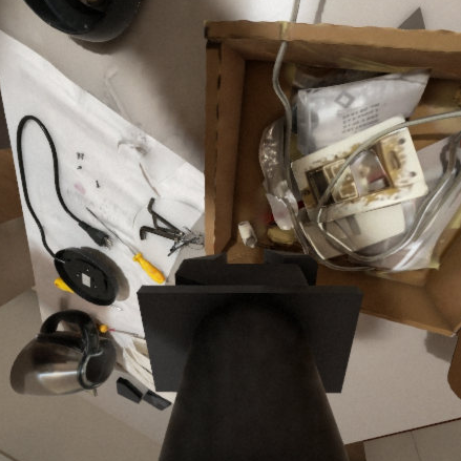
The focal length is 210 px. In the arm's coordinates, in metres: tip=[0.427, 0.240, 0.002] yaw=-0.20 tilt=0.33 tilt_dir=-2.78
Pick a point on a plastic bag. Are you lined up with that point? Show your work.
Plastic bag: at (363, 93)
Going straight down, the gripper lands at: (263, 216)
Error right in the image ≈ 0.081 m
Error up in the image ≈ 0.135 m
Image right, in the arm's axes = (cos(yaw), sin(yaw)) = (cos(-0.20), sin(-0.20)) = (0.980, -0.199)
Image up, in the arm's axes = (-sin(yaw), cos(yaw)) = (0.199, 0.980)
Move = error right × image right + error up × image up = 0.081 × (0.980, -0.199) + 0.135 × (0.199, 0.980) = (0.106, 0.116) m
Goal = tip + move = (0.427, 0.240) + (0.106, 0.116) = (0.533, 0.356) m
Distance to move = √(0.106² + 0.116²) = 0.157 m
Lined up (within 0.02 m)? 0.157 ≥ 0.02, so no
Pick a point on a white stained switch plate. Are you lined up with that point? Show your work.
White stained switch plate: at (389, 162)
Going straight down, the gripper lands at: (263, 216)
Error right in the image ≈ 0.114 m
Error up in the image ≈ 0.084 m
Image right, in the arm's axes = (cos(yaw), sin(yaw)) = (cos(-0.20), sin(-0.20)) = (0.980, -0.199)
Image up, in the arm's axes = (-sin(yaw), cos(yaw)) = (0.199, 0.980)
Move = error right × image right + error up × image up = 0.114 × (0.980, -0.199) + 0.084 × (0.199, 0.980) = (0.128, 0.060) m
Goal = tip + move = (0.427, 0.240) + (0.128, 0.060) = (0.555, 0.300) m
Distance to move = √(0.128² + 0.060²) = 0.141 m
Lined up (within 0.02 m)? 0.141 ≥ 0.02, so no
